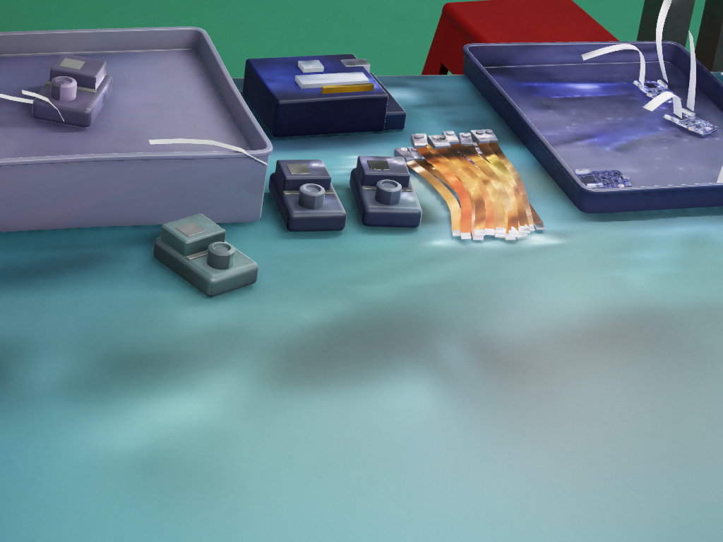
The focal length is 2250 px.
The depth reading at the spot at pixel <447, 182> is 2.54m.
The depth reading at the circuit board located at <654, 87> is 2.84m.
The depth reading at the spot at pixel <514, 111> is 2.68m.
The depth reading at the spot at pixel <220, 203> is 2.40m.
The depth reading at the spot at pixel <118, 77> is 2.56m.
